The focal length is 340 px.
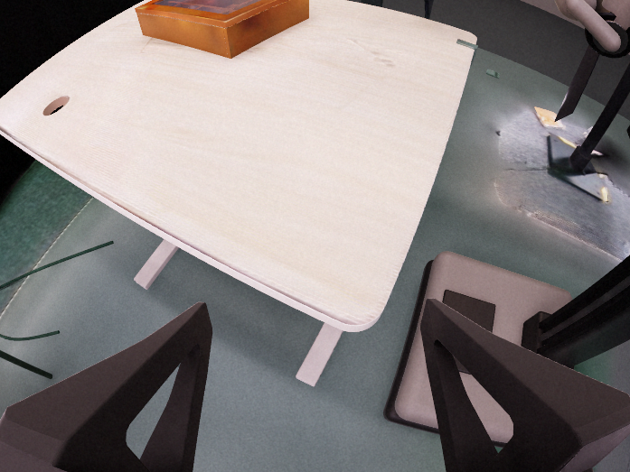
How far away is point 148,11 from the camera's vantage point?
1.507 feet

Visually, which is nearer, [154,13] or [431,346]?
[431,346]

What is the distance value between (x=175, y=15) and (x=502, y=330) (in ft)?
3.191

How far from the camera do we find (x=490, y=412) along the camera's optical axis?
659 millimetres

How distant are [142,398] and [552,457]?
8.3 cm

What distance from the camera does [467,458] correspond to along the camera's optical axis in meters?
0.080

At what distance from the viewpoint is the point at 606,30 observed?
1.012 ft

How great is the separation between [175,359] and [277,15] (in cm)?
54.0

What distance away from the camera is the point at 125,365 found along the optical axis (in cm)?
6.4

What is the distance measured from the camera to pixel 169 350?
0.261ft

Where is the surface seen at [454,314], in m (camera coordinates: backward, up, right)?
(-0.095, -0.023, 0.041)

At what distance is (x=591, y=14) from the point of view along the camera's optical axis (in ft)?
1.013

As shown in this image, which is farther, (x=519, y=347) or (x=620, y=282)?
(x=620, y=282)

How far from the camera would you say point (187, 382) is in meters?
0.096

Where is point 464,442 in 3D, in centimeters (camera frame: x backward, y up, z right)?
(-8.3, -6.2, 4.4)

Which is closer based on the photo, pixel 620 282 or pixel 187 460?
pixel 187 460

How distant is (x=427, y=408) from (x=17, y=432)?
0.792m
